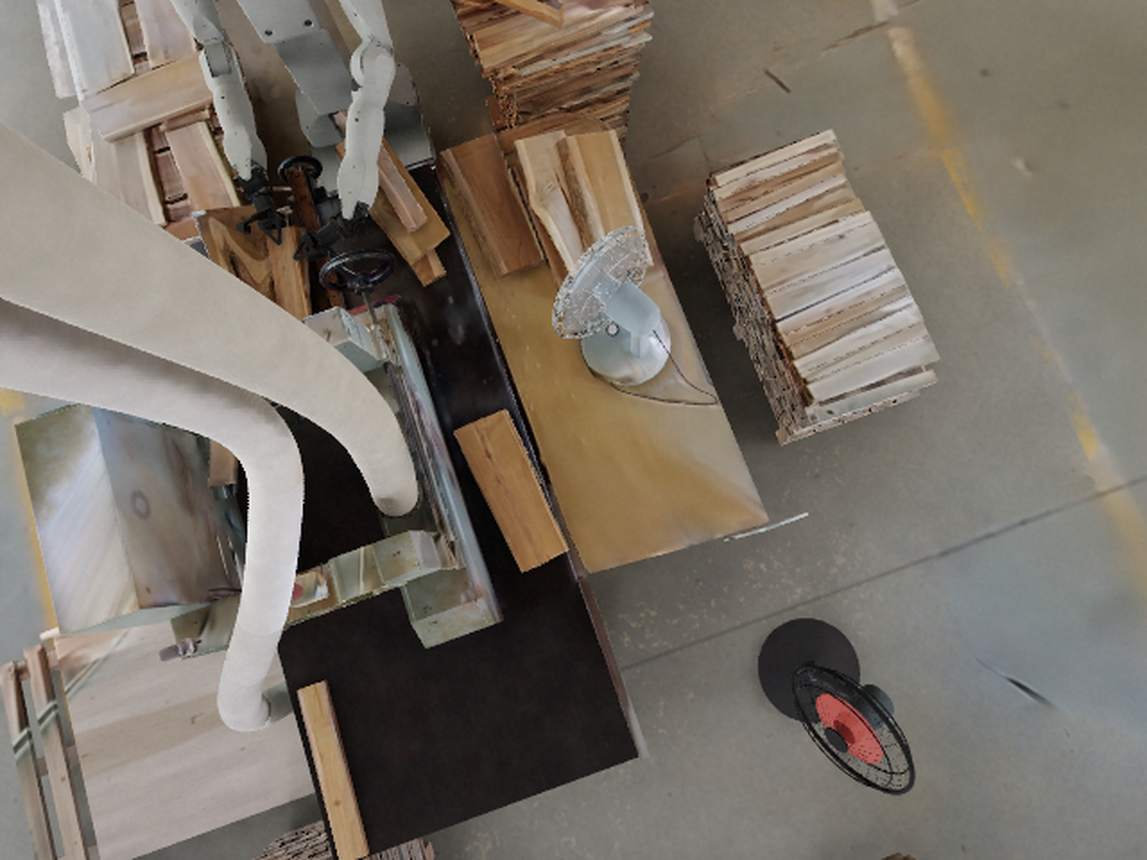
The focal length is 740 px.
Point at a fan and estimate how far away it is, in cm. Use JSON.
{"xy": [628, 314], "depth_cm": 188.8}
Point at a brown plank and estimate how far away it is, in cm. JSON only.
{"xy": [493, 464], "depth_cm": 221.6}
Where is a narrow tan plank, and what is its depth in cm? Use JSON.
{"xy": [328, 762], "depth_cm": 208.1}
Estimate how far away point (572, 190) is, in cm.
234.0
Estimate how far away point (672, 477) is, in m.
2.228
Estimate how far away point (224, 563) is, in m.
2.043
